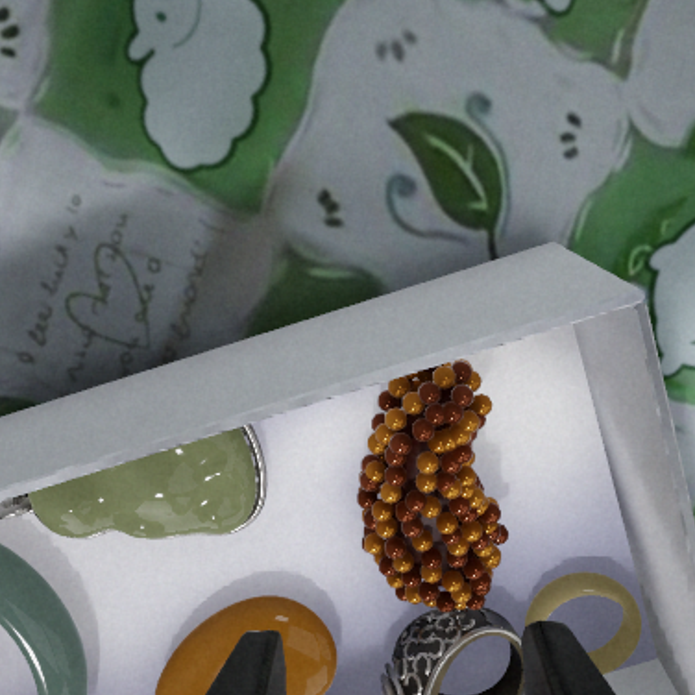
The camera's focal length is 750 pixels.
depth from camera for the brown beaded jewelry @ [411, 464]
About 0.135m

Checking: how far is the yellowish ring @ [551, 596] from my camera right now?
About 0.149m

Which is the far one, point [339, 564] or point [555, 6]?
Point [339, 564]

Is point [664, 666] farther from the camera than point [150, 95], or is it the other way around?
Point [664, 666]

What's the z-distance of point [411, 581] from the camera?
About 0.141m

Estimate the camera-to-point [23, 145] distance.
About 0.133m

